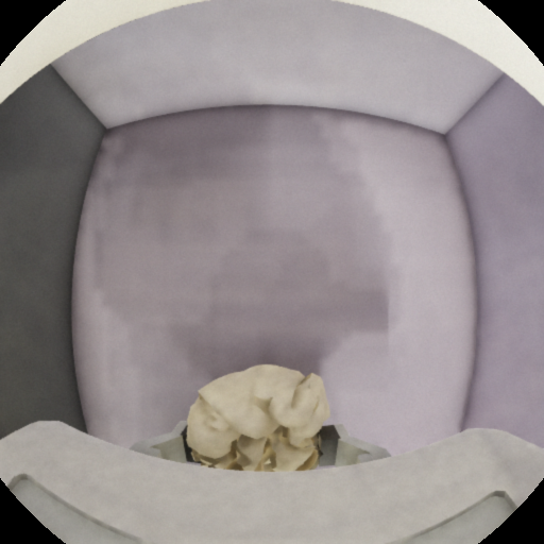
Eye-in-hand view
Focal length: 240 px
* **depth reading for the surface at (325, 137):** 170 mm
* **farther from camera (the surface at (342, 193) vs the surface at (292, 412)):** the surface at (342, 193)
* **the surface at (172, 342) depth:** 151 mm
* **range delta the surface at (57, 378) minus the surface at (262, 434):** 42 mm
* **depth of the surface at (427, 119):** 162 mm
